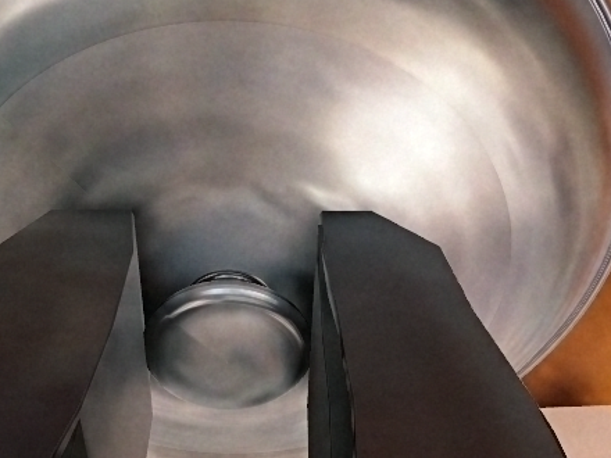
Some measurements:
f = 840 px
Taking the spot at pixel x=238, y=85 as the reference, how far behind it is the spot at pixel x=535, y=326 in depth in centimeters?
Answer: approximately 2.6 cm
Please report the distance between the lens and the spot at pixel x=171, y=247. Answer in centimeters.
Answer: approximately 8.6 cm
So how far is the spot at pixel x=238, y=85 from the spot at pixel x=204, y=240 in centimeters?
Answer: approximately 1.7 cm
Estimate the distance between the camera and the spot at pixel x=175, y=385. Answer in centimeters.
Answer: approximately 8.7 cm
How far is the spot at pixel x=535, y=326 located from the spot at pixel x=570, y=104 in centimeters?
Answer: approximately 3.0 cm
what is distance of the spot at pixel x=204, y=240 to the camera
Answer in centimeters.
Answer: approximately 8.6 cm
